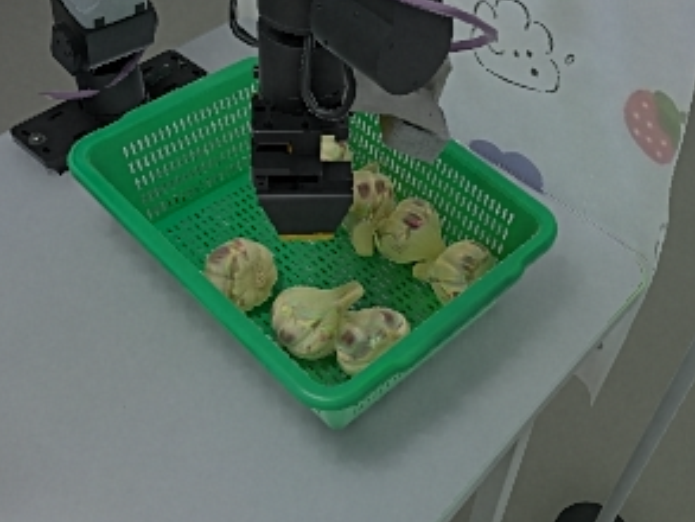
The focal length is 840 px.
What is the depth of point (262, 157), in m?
0.523
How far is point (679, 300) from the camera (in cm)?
177.6
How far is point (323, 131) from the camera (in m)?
0.525
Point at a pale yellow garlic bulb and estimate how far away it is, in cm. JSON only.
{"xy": [292, 321], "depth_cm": 66.8}
